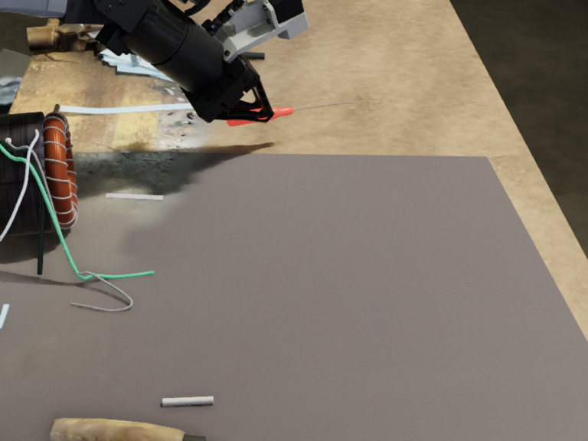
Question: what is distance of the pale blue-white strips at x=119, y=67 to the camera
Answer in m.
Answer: 1.201 metres

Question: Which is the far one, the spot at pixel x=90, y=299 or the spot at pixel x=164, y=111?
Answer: the spot at pixel x=164, y=111

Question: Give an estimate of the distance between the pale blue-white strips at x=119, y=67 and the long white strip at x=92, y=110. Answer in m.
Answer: 0.106 metres

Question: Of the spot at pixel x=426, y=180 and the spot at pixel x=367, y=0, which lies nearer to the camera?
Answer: the spot at pixel x=426, y=180

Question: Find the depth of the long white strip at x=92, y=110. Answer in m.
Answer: 1.116 metres

